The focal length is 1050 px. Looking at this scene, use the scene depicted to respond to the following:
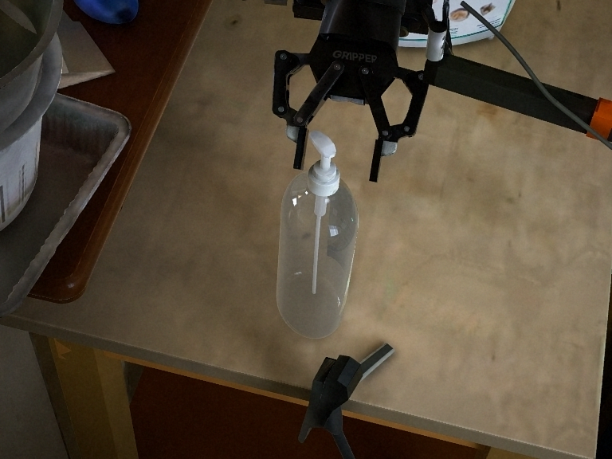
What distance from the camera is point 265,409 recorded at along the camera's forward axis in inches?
68.98

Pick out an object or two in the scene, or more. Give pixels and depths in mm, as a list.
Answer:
- soap dispenser bottle [304,242]: 971 mm

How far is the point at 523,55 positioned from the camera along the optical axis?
1.385m

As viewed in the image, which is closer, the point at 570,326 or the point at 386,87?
the point at 386,87

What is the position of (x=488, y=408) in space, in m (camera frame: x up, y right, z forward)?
(-0.183, 0.187, 1.068)

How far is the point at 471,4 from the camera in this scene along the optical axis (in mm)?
1320

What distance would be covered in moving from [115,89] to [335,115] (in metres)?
0.320

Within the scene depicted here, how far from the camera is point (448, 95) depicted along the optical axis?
1.334 metres

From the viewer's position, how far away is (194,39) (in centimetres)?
116.3

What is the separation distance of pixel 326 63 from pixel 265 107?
0.374m

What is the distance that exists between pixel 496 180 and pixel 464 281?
6.19 inches

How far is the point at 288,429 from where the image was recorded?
1733 mm

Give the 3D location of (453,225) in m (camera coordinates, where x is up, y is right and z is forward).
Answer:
(0.005, 0.171, 1.208)

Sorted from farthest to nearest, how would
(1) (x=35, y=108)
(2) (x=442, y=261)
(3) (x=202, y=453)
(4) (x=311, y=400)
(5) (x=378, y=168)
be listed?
1. (3) (x=202, y=453)
2. (2) (x=442, y=261)
3. (4) (x=311, y=400)
4. (5) (x=378, y=168)
5. (1) (x=35, y=108)

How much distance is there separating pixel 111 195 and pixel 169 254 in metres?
0.176

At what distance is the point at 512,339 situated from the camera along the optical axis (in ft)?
3.672

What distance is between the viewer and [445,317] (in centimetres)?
113.1

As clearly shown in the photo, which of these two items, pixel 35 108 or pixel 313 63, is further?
pixel 313 63
